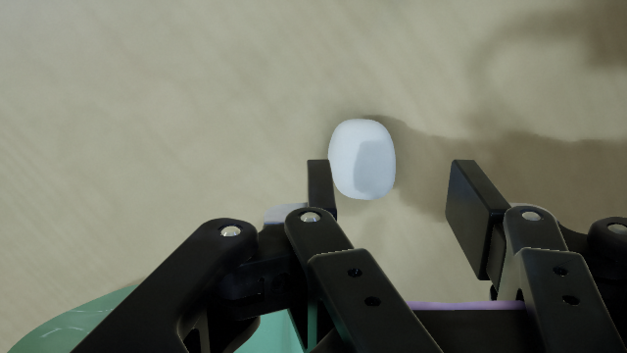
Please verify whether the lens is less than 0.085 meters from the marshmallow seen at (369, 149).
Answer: Nope
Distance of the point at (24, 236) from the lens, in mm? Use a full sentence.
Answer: The range from the camera to the point at (24, 236) is 237 millimeters.
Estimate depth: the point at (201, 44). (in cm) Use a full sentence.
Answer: Measured from the camera, the point at (201, 44) is 20.5 centimeters away.
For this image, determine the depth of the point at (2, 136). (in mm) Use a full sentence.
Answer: The depth of the point at (2, 136) is 218 millimeters.
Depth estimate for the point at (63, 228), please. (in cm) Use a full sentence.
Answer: In camera coordinates, the point at (63, 228) has a depth of 23.6 centimeters.
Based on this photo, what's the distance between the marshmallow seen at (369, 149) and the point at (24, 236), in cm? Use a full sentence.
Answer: The distance from the marshmallow seen at (369, 149) to the point at (24, 236) is 16.1 centimeters.
